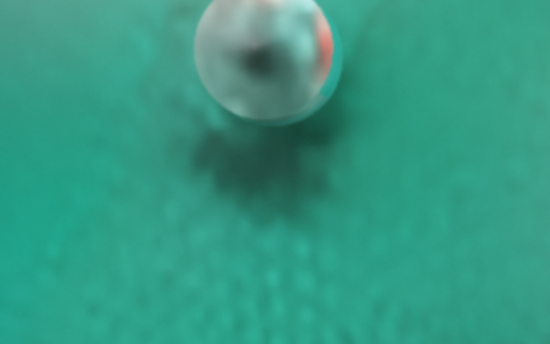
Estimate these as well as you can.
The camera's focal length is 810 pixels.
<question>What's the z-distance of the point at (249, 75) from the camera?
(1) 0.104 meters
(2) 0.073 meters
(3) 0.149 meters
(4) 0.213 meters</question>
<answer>1</answer>
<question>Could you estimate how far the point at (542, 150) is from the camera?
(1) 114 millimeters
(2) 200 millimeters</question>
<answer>1</answer>
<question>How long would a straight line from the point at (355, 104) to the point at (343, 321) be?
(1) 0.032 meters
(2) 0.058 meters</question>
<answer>1</answer>
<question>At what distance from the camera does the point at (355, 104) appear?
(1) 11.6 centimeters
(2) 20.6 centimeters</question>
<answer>1</answer>
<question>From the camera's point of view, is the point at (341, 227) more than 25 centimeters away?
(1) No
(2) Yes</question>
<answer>1</answer>
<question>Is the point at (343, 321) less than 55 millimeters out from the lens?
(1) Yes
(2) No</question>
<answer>2</answer>
